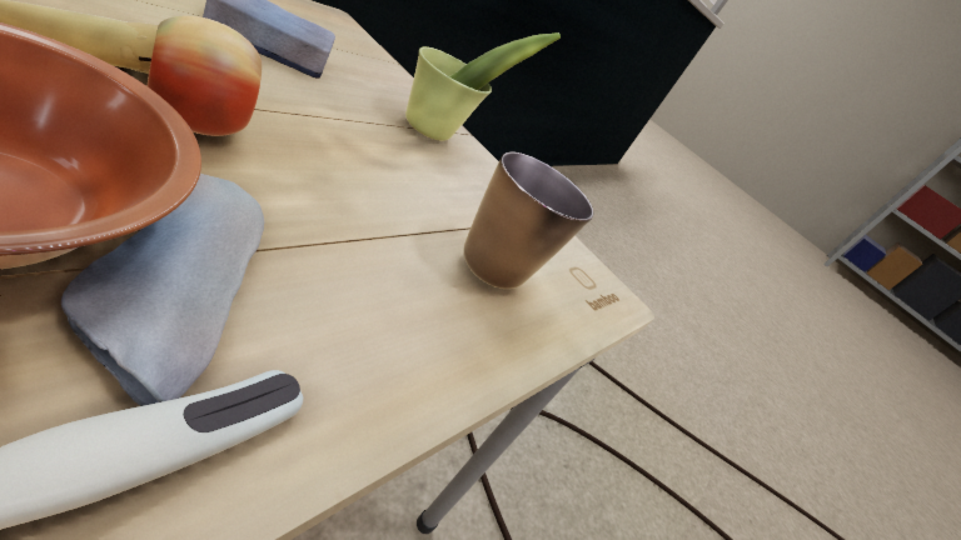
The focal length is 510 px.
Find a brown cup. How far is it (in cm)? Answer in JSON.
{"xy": [514, 201], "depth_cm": 33.0}
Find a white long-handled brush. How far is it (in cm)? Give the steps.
Location: (214, 419)
Edges: (135, 407), (156, 478)
Size in the image = √((156 - 135)² + (478 - 407)²) = 74 px
True size ≈ 2.6 cm
Distance from the camera = focal length × true size / size in the image = 510 × 2.6 / 74 = 17.9 cm
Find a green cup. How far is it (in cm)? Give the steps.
Location: (432, 118)
Edges: (414, 73), (466, 119)
Size in the image = √((466 - 414)² + (119 - 73)²) = 69 px
True size ≈ 6.6 cm
Distance from the camera = focal length × true size / size in the image = 510 × 6.6 / 69 = 48.8 cm
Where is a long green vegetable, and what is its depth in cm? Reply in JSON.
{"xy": [512, 55], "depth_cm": 50.9}
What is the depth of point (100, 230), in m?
0.188
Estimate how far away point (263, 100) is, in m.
0.418
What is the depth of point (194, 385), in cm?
21.4
